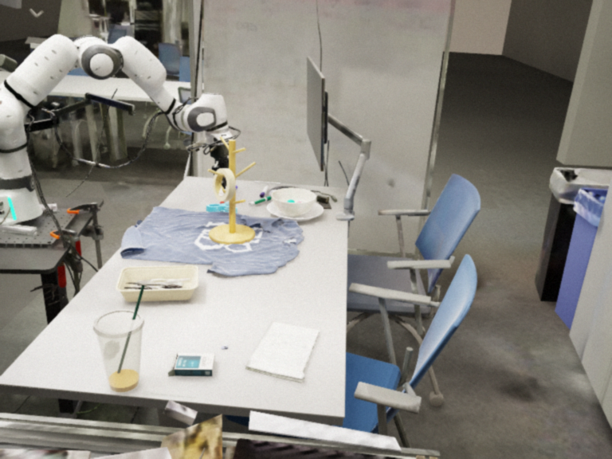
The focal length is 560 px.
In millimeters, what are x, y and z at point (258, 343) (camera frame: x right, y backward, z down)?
(-118, -1393, 283)

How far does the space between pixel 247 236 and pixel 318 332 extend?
627mm

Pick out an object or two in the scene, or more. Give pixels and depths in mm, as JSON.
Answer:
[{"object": "chair", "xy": [365, 407], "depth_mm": 1630}, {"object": "wooden rack", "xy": [220, 232], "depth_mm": 1997}, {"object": "white napkin", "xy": [292, 355], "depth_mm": 1357}, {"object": "clear plastic cup", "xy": [127, 370], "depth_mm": 1182}]

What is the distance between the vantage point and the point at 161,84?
73.85 inches

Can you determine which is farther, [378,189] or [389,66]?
[378,189]

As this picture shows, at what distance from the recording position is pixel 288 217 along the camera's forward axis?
86.81 inches

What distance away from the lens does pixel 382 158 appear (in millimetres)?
3090

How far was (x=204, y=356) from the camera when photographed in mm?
1305

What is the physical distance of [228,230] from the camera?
6.608 feet

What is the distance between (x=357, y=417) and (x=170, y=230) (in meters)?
0.92

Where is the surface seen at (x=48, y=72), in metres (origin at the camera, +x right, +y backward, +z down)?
(-0.771, -1.673, -0.468)

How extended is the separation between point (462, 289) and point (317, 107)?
42.39 inches

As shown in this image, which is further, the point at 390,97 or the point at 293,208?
the point at 390,97

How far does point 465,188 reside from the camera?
2285 mm

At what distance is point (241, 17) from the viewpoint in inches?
112.79

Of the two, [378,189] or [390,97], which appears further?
[378,189]

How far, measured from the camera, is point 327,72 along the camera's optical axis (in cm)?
293.6

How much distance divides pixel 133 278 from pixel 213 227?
1.563ft
